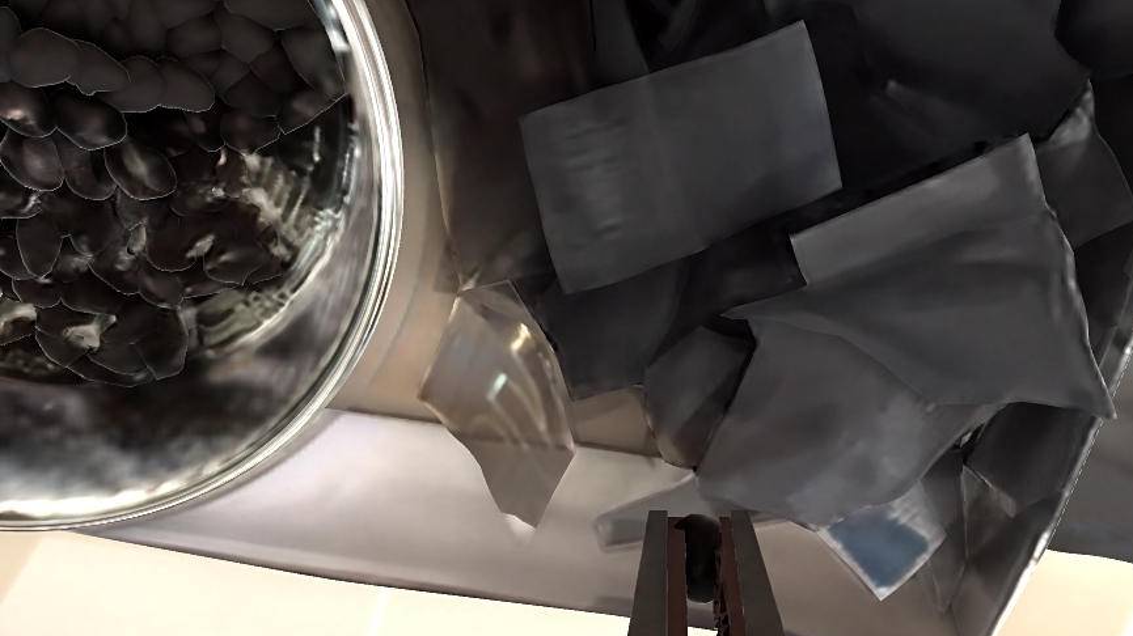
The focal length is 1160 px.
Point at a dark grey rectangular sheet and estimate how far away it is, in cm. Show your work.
Position in the image: (757, 113)
Endpoints: (538, 209), (827, 110)
Span in the image = sqrt((827 - 538)**2 + (209 - 110)**2) = 305 px
Real span ~ 6.7 cm
Distance from the camera = focal length * real span / span in the image = 1160 * 6.7 / 305 = 25.5 cm
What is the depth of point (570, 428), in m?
0.347
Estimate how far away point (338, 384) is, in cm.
28.2
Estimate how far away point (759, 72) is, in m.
0.242
